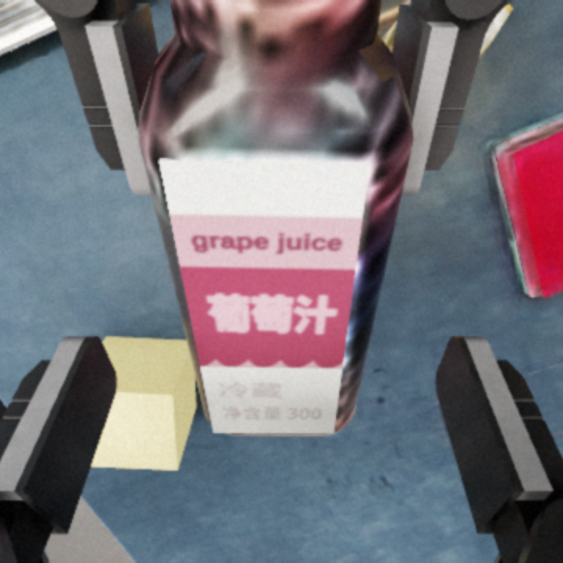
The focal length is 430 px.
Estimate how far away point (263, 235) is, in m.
0.093
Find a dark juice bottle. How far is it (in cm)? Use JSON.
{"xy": [283, 129], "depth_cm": 7.8}
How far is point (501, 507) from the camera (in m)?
0.079
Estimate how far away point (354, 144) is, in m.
0.079
